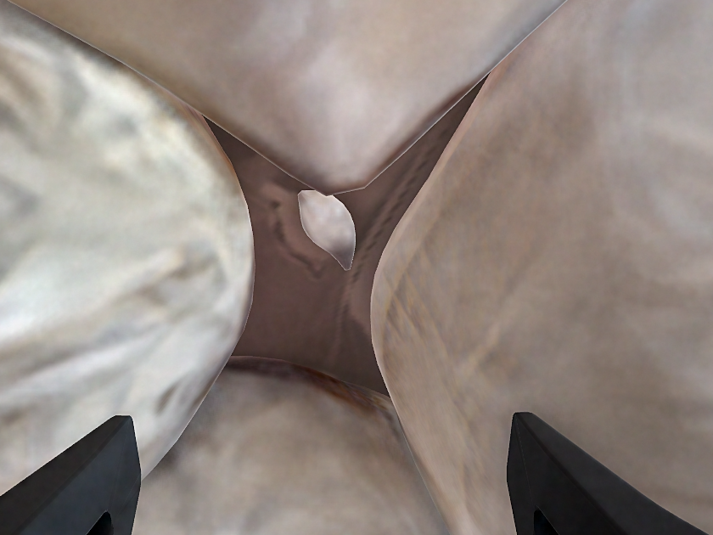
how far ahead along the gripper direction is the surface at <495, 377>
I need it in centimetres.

2

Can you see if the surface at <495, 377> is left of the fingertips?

No.

